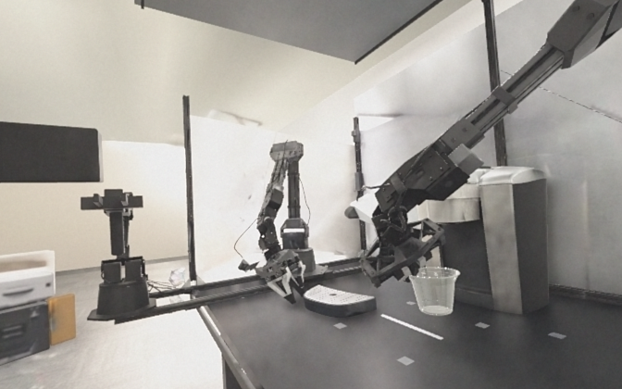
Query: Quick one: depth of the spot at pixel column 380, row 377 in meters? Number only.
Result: 0.398
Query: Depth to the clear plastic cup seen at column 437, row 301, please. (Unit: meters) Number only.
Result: 0.513
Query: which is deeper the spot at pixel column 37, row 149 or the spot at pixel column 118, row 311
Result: spot at pixel column 118, row 311
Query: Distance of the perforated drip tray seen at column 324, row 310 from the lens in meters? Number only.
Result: 0.636
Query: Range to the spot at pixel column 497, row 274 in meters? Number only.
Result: 0.615
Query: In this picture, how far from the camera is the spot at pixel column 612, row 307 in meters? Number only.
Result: 0.604
